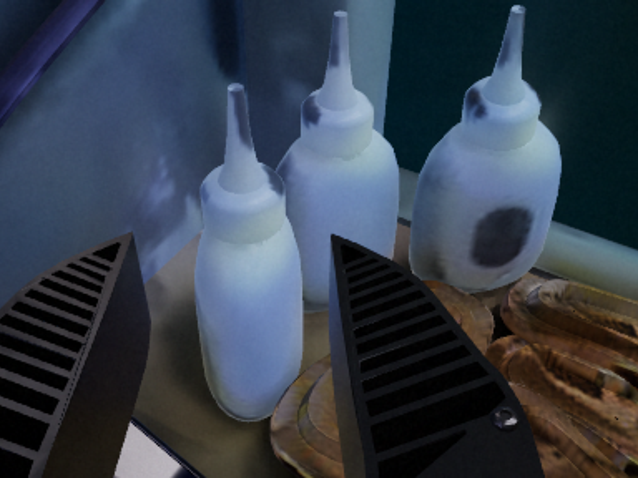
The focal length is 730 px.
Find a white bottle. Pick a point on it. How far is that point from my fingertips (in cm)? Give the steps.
Where the fingertips would meet: pixel (237, 283), depth ≈ 14.1 cm
White bottle: pixel (250, 331), depth ≈ 18.7 cm
Forward = object depth − fingertip depth = 18.7 − 14.1 = 4.6 cm
Right of the fingertips ≈ -0.1 cm
Down from the fingertips ≈ 1.5 cm
Total distance = √(forward² + right² + down²) = √(4.6² + (-0.1)² + 1.5²) = 4.8 cm
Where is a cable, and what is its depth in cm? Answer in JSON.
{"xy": [45, 48], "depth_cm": 17.3}
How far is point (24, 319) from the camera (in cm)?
11.5
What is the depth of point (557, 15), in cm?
42.1
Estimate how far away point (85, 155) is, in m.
0.209
